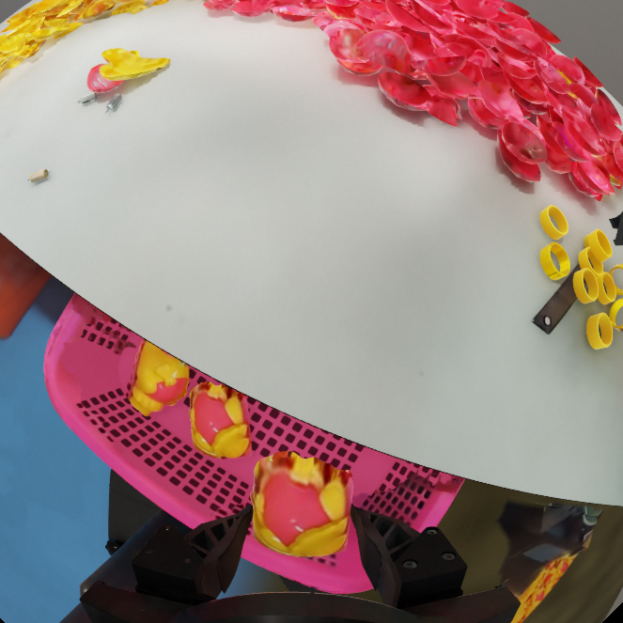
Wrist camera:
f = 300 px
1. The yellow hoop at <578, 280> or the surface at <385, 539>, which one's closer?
The surface at <385, 539>.
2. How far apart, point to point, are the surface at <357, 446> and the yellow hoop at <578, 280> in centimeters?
Around 25 cm.
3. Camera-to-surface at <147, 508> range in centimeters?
Around 64 cm.
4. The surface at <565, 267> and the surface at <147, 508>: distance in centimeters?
Around 99 cm.
